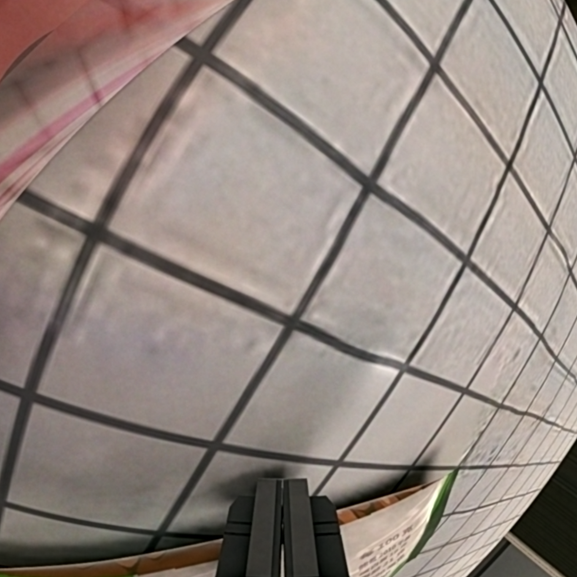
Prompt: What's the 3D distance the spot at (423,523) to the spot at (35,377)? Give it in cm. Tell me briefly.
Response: Measured point to point, the spot at (423,523) and the spot at (35,377) are 15.8 centimeters apart.

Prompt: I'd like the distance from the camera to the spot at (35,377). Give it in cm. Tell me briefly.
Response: The spot at (35,377) is at a depth of 6.6 centimeters.

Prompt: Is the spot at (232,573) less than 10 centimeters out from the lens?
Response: Yes

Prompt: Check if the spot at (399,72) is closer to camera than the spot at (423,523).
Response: Yes

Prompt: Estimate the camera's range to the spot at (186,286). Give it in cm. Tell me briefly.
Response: The z-distance from the camera to the spot at (186,286) is 7.5 centimeters.

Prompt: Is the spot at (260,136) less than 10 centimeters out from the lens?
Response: Yes

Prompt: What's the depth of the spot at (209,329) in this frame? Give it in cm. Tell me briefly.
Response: Along the camera's viewing axis, the spot at (209,329) is 8.0 centimeters out.

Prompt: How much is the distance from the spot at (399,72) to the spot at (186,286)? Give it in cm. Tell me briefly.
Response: The estimated distance from the spot at (186,286) to the spot at (399,72) is 6.9 centimeters.

